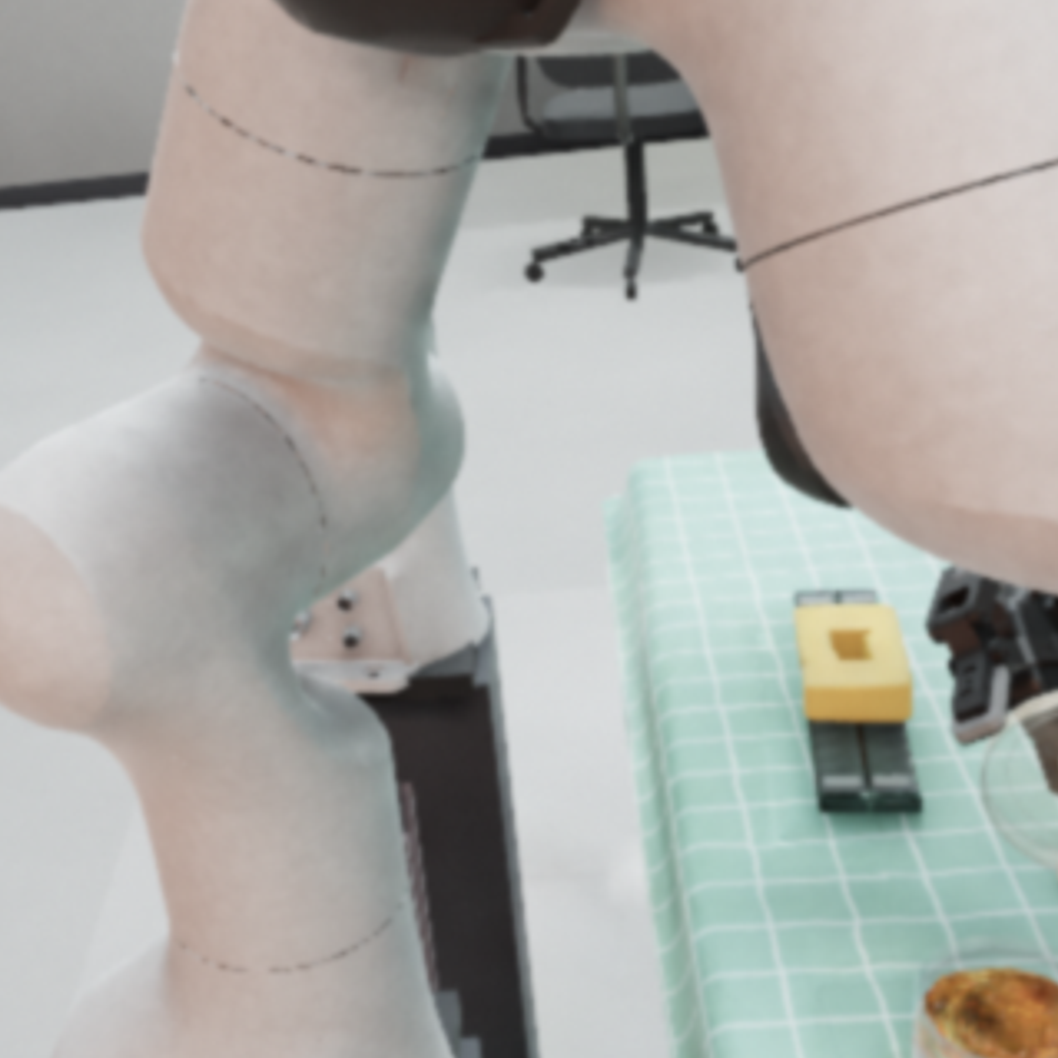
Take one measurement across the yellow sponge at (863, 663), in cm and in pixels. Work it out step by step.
Real span ≈ 6.8 cm
Opposite edges: (800, 663), (907, 663)
Span in the image = 907 − 800 = 107 px
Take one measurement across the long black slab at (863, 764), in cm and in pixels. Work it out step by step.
Real span ≈ 6.1 cm
Opposite edges: (813, 764), (914, 764)
Span in the image = 914 − 813 = 101 px
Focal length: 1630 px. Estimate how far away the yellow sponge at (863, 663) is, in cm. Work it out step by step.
Distance = focal length × real span / span in the image = 1630 × 6.8 / 107 = 103.6 cm
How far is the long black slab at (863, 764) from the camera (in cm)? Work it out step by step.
Distance = focal length × real span / span in the image = 1630 × 6.1 / 101 = 98.4 cm
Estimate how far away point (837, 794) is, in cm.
98.6
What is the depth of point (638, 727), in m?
1.184
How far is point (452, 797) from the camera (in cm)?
122.6
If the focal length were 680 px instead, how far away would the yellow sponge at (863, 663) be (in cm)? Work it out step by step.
Distance = focal length × real span / span in the image = 680 × 6.8 / 107 = 43.2 cm
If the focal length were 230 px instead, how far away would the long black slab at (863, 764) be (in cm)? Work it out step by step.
Distance = focal length × real span / span in the image = 230 × 6.1 / 101 = 13.9 cm
